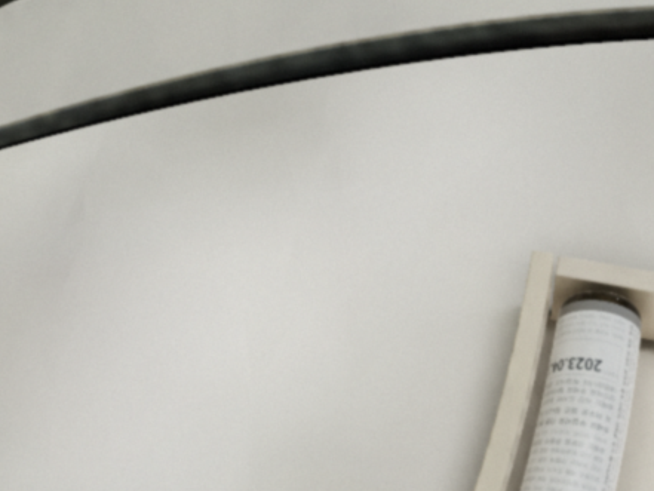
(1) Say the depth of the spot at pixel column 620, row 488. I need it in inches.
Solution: 5.8in
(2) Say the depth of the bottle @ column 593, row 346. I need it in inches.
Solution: 5.7in
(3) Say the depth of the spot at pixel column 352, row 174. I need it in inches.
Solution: 9.0in
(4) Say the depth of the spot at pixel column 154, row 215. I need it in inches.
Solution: 9.7in
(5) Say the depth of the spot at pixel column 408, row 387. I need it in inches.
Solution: 7.1in
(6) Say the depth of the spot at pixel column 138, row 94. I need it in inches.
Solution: 11.9in
